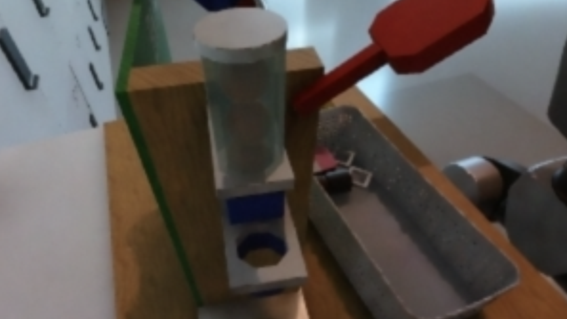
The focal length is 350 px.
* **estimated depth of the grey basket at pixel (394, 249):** 35.1 centimetres
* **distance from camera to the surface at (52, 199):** 39.9 centimetres
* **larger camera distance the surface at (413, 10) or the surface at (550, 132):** the surface at (550, 132)
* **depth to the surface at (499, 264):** 28.8 centimetres
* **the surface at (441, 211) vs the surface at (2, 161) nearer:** the surface at (441, 211)
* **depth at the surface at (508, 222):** 47.6 centimetres
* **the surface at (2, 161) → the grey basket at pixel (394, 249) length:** 50.8 centimetres
